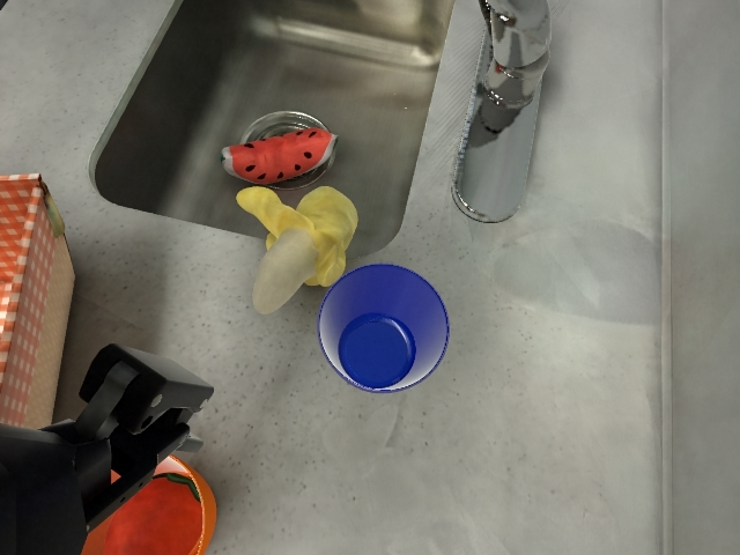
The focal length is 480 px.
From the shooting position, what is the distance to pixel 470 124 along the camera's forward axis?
41.3 cm

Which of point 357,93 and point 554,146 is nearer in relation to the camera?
point 554,146

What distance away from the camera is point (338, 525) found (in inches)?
12.16

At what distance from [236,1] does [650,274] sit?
0.566m

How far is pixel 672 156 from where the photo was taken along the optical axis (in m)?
0.421

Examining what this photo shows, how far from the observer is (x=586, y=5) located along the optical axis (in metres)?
0.495

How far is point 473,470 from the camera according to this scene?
325 millimetres

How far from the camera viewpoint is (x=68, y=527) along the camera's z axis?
0.135m

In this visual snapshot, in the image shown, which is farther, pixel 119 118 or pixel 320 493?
pixel 119 118

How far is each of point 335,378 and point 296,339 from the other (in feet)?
0.134

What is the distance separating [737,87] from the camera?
354 mm

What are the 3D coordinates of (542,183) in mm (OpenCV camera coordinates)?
(148, -81, 412)

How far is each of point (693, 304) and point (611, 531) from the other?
16.8 centimetres

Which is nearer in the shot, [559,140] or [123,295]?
[123,295]

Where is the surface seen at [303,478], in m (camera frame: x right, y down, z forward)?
(-0.044, 0.133, 0.318)

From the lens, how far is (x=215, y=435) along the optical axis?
32.5cm

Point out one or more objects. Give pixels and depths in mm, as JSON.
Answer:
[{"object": "blue cup", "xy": [380, 315], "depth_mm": 349}, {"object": "faucet", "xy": [507, 125], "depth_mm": 413}, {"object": "watermelon slice toy", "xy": [274, 165], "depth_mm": 550}, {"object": "banana", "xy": [328, 214], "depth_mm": 344}]

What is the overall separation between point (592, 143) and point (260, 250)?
1.004 ft
